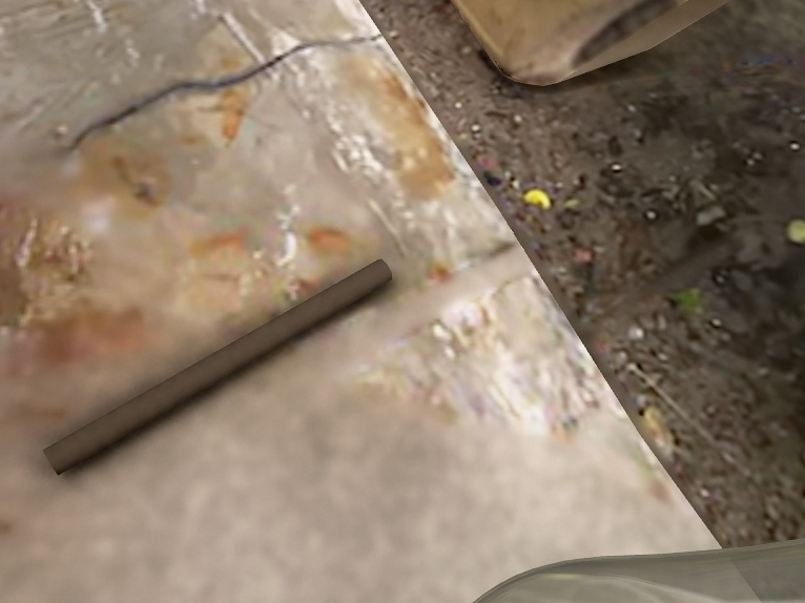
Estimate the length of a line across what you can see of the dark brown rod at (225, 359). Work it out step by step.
Real span ≈ 13.3 cm
Opposite edges: (49, 463), (387, 265)
Span in pixels = √((387 − 49)² + (463 − 265)²) = 392 px
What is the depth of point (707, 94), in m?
0.534
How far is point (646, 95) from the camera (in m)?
0.521
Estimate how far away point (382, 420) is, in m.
0.305
